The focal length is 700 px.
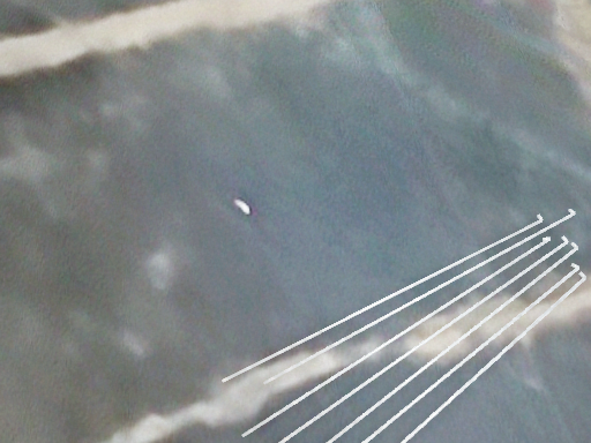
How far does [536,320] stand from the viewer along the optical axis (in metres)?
0.499

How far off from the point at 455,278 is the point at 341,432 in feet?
0.463

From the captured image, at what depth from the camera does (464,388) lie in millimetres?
478

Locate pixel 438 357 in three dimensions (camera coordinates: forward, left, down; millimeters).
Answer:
(491, -100, 95)

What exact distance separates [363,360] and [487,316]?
95mm

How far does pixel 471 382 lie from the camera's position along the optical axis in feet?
1.576

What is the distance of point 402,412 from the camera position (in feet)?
1.553

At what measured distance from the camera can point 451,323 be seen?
1.648 feet

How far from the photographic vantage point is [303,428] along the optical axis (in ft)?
1.554

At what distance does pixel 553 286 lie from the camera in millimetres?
510

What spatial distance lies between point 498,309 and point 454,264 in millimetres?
46

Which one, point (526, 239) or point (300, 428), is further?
point (526, 239)

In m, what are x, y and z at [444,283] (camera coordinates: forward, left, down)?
(0.518, -0.111, 0.046)

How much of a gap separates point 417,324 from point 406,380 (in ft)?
0.137

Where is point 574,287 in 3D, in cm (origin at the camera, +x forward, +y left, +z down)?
(50.8, -20.2, 4.8)

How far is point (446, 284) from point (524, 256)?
0.064 meters

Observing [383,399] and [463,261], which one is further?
[463,261]

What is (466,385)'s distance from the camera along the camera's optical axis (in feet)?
1.571

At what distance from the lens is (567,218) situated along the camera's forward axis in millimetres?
538

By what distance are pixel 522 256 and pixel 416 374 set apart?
123 millimetres

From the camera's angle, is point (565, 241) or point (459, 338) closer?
point (459, 338)
